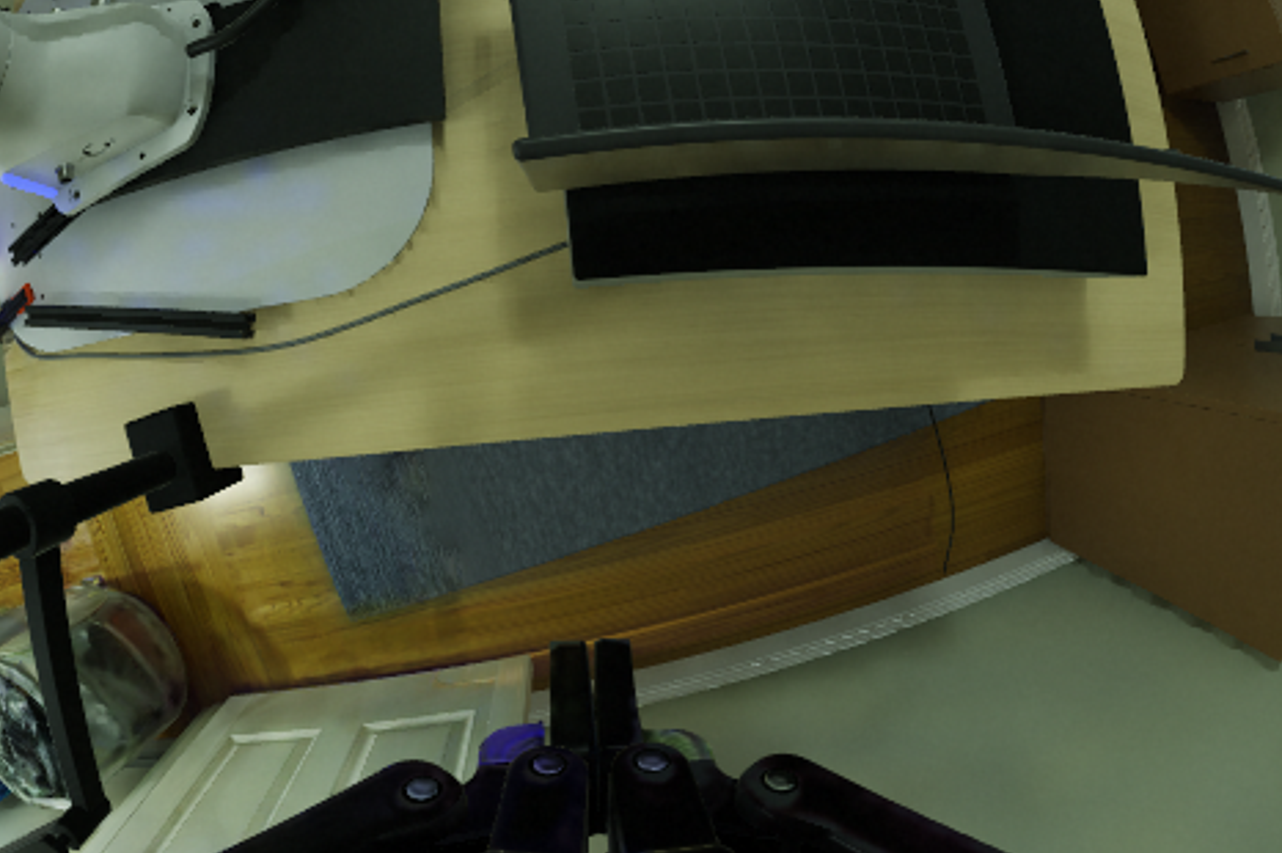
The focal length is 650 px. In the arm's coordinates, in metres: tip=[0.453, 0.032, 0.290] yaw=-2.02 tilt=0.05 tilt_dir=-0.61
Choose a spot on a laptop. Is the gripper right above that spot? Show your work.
Laptop: pixel (793, 31)
Going straight down, the gripper lands at: (567, 430)
Offset right in the image ≈ 0.139 m
Offset up in the image ≈ 0.269 m
Image right, in the arm's axes = (cos(yaw), sin(yaw)) = (cos(-2.02), sin(-2.02)) = (-0.434, -0.901)
Image up, in the arm's axes = (-sin(yaw), cos(yaw)) = (0.901, -0.434)
Move = offset right × image right + offset up × image up = 0.139 × (-0.434, -0.901) + 0.269 × (0.901, -0.434) = (0.182, -0.242) m
Goal = tip + move = (0.453, 0.032) + (0.182, -0.242) = (0.635, -0.210) m
Length of the move = √(0.182² + (-0.242)²) = 0.303 m
Lined up (within 0.02 m)? 0.303 ≥ 0.02, so no
